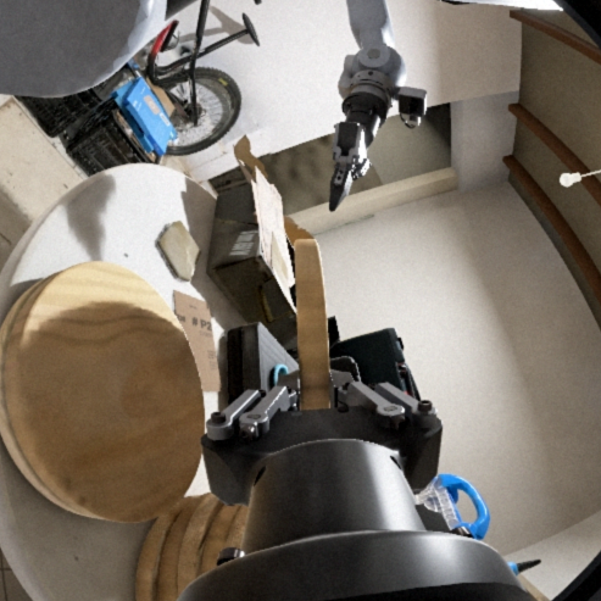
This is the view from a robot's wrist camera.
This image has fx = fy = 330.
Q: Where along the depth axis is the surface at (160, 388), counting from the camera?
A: About 0.253 metres from the camera.
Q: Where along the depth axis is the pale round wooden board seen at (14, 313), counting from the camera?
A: About 0.151 metres from the camera.
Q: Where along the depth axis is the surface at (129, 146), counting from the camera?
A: About 1.060 metres from the camera.
